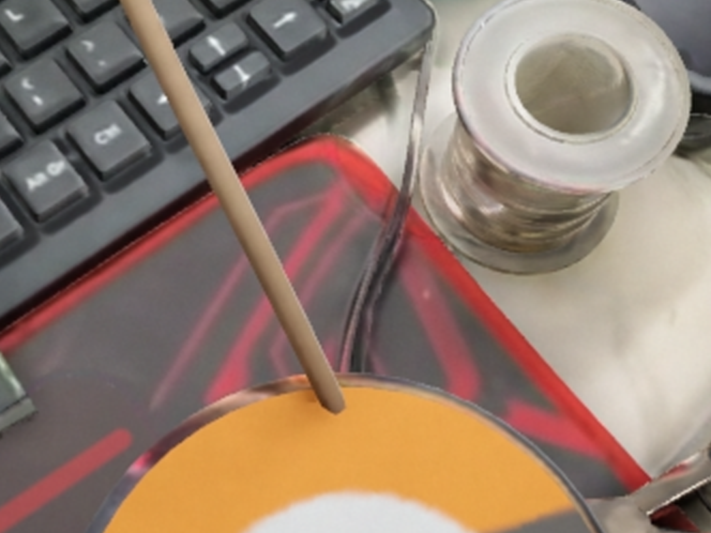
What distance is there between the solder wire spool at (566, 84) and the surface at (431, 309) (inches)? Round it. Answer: 2 inches.
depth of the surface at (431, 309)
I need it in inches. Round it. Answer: 9 inches.
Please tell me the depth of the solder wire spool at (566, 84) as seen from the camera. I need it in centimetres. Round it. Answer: 24 centimetres.
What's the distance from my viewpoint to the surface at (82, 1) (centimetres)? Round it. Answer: 25 centimetres.
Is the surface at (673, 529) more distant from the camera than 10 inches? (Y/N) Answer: N.
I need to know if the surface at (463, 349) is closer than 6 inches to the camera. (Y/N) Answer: N.
